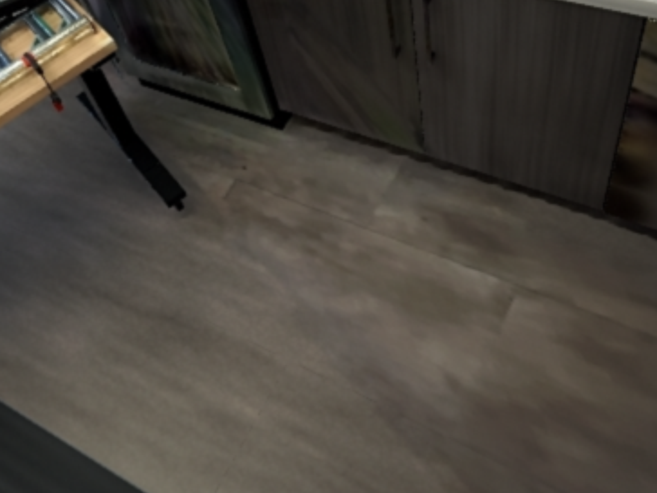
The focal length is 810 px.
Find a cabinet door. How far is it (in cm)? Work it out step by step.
Location: (562, 71)
Edge pixels: (418, 72), (624, 113)
Size in pixels = √((624 − 418)² + (113 − 72)²) = 210 px
Physical size ≈ 49.2 cm
Depth = focal length × physical size ÷ size in pixels = 810 × 49.2 ÷ 210 = 189.8 cm
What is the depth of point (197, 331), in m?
2.301
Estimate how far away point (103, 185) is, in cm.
270.3
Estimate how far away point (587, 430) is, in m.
1.912
